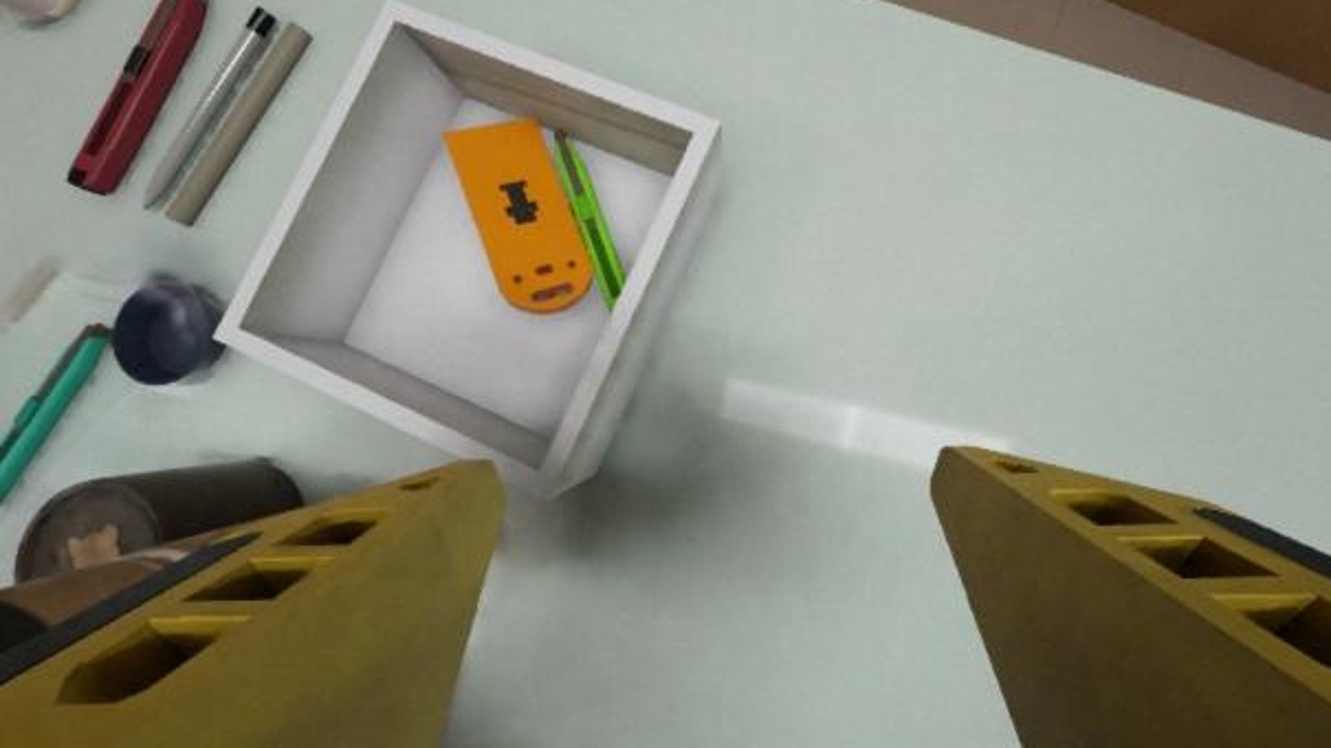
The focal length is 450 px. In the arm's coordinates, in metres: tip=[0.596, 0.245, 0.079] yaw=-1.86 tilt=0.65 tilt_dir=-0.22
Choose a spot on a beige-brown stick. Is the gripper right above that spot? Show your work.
Beige-brown stick: at (225, 141)
Spot straight below the gripper: (727, 428)
Error right in the image ≈ -0.276 m
Error up in the image ≈ 0.166 m
Image right, in the arm's axes = (cos(yaw), sin(yaw)) = (cos(-1.86), sin(-1.86)) = (-0.285, -0.958)
Image up, in the arm's axes = (-sin(yaw), cos(yaw)) = (0.958, -0.285)
Move = error right · image right + error up · image up = -0.276 · (-0.285, -0.958) + 0.166 · (0.958, -0.285) = (0.238, 0.217) m
Target = tip + move = (0.596, 0.245) + (0.238, 0.217) = (0.834, 0.462) m
Length of the move = √(0.238² + 0.217²) = 0.322 m
Lined up (within 0.02 m)? 0.322 ≥ 0.02, so no
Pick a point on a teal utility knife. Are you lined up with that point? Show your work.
Teal utility knife: at (36, 419)
Spot straight below the gripper: (727, 428)
Error right in the image ≈ -0.375 m
Error up in the image ≈ 0.015 m
Image right, in the arm's axes = (cos(yaw), sin(yaw)) = (cos(-1.86), sin(-1.86)) = (-0.285, -0.958)
Image up, in the arm's axes = (-sin(yaw), cos(yaw)) = (0.958, -0.285)
Move = error right · image right + error up · image up = -0.375 · (-0.285, -0.958) + 0.015 · (0.958, -0.285) = (0.121, 0.355) m
Target = tip + move = (0.596, 0.245) + (0.121, 0.355) = (0.717, 0.600) m
Length of the move = √(0.121² + 0.355²) = 0.375 m
Lined up (within 0.02 m)? 0.375 ≥ 0.02, so no
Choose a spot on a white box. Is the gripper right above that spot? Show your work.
White box: at (337, 256)
Spot straight below the gripper: (727, 428)
Error right in the image ≈ -0.183 m
Error up in the image ≈ 0.089 m
Image right, in the arm's axes = (cos(yaw), sin(yaw)) = (cos(-1.86), sin(-1.86)) = (-0.285, -0.958)
Image up, in the arm's axes = (-sin(yaw), cos(yaw)) = (0.958, -0.285)
Move = error right · image right + error up · image up = -0.183 · (-0.285, -0.958) + 0.089 · (0.958, -0.285) = (0.137, 0.150) m
Target = tip + move = (0.596, 0.245) + (0.137, 0.150) = (0.733, 0.395) m
Length of the move = √(0.137² + 0.150²) = 0.203 m
Lined up (within 0.02 m)? 0.203 ≥ 0.02, so no
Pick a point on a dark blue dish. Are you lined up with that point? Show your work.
Dark blue dish: at (150, 328)
Spot straight below the gripper: (727, 428)
Error right in the image ≈ -0.320 m
Error up in the image ≈ 0.063 m
Image right, in the arm's axes = (cos(yaw), sin(yaw)) = (cos(-1.86), sin(-1.86)) = (-0.285, -0.958)
Image up, in the arm's axes = (-sin(yaw), cos(yaw)) = (0.958, -0.285)
Move = error right · image right + error up · image up = -0.320 · (-0.285, -0.958) + 0.063 · (0.958, -0.285) = (0.152, 0.289) m
Target = tip + move = (0.596, 0.245) + (0.152, 0.289) = (0.748, 0.534) m
Length of the move = √(0.152² + 0.289²) = 0.327 m
Lined up (within 0.02 m)? 0.327 ≥ 0.02, so no
